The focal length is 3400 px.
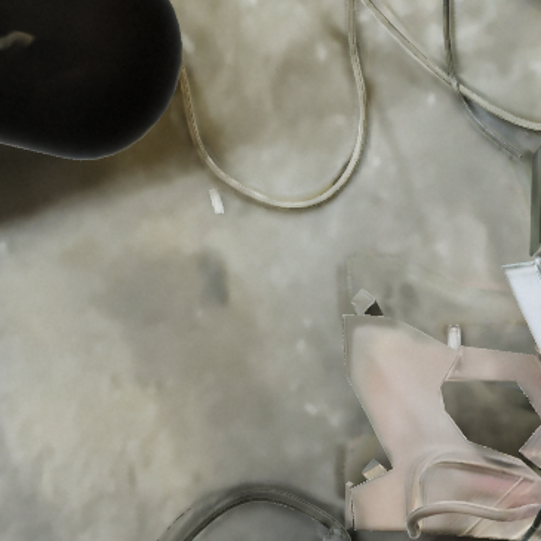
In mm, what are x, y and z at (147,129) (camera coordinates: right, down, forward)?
(-106, -122, 2936)

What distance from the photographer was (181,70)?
3087mm

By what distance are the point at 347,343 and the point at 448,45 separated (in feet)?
1.01

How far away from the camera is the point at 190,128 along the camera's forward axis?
307.2 cm

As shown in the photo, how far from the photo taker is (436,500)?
9.554 feet

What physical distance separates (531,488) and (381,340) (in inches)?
7.20

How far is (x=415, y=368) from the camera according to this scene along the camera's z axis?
9.604 ft

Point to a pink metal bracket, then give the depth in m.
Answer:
(435, 485), 2.913 m

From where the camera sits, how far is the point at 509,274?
113.17 inches

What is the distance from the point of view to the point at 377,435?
2931mm

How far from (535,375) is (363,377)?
0.485 ft

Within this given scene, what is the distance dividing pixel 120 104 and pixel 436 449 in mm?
400

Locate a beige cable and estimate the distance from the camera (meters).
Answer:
[186,86], 3.082 meters

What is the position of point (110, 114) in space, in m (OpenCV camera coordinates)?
(-0.136, -0.132, 2.884)

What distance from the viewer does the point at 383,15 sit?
3097mm

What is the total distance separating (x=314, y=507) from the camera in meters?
3.03
